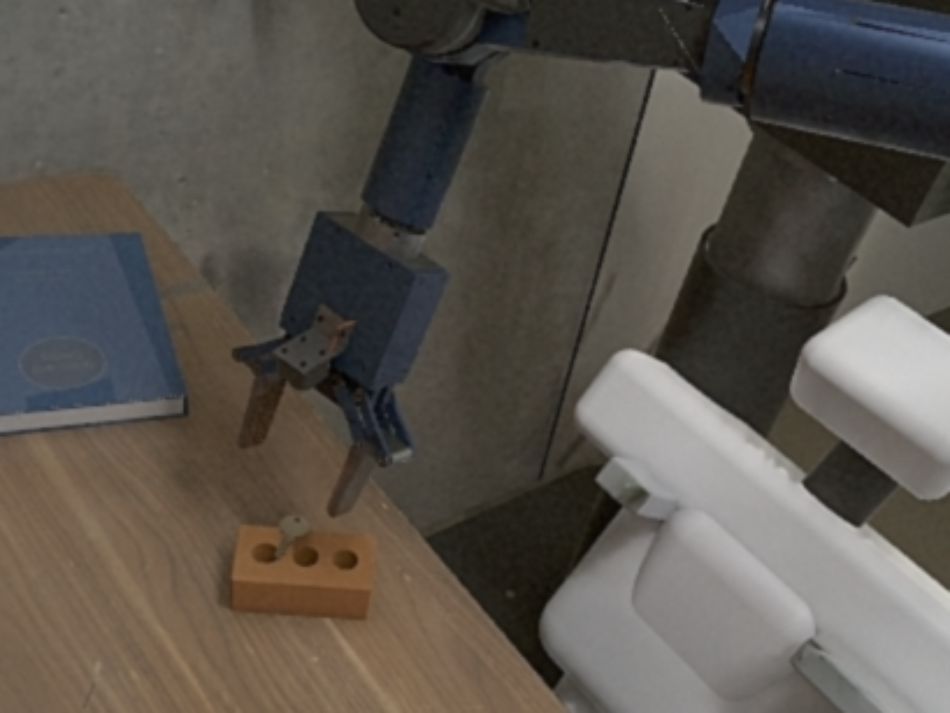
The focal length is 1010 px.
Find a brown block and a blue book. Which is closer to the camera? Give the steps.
Brown block: pixel (321, 567), depth: about 73.7 cm
Blue book: pixel (66, 305), depth: about 89.5 cm
Compare the depths: 73.7 < 89.5
Closer to the camera: brown block
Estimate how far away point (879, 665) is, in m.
0.88
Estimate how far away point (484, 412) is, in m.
1.88
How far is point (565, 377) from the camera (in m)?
1.98
